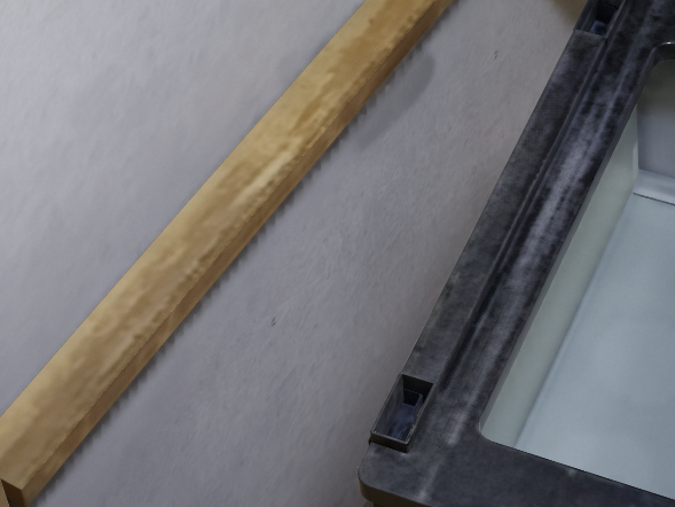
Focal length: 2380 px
The point at <617, 313> — depth? Tell me briefly.
Answer: About 1.44 m.
How far are the point at <518, 410> and the point at <466, 382> from each other? Tell me briefly.
Answer: Approximately 0.17 m.
From where this photo was taken, how far away is the point at <471, 301>? Answer in a sentence.
Answer: I'd say 1.23 m.
